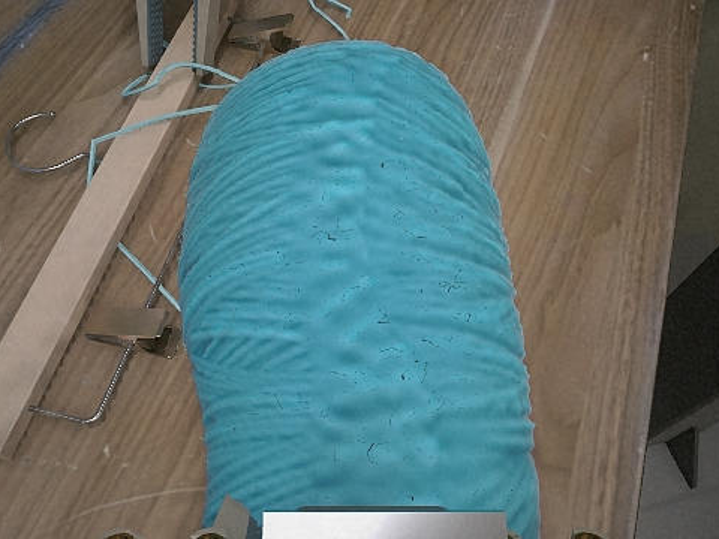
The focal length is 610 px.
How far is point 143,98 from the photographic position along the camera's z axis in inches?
15.29

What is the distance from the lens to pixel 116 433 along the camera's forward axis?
11.40 inches

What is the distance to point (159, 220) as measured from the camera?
35.7cm

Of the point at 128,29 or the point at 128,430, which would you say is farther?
the point at 128,29

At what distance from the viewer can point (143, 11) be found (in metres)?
0.383

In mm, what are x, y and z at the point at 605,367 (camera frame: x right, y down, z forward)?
(127, 51, 324)

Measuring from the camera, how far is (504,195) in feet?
1.248

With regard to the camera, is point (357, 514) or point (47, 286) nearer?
point (357, 514)

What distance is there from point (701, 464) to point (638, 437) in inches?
26.87

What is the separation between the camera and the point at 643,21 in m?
0.476

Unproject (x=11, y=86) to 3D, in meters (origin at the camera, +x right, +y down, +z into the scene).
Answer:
(-0.244, -0.128, 0.409)

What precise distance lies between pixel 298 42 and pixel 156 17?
0.336ft

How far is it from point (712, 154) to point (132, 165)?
1.207 m

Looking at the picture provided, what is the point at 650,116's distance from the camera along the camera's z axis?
42.3cm

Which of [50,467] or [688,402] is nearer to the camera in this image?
[50,467]

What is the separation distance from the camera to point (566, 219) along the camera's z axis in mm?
373
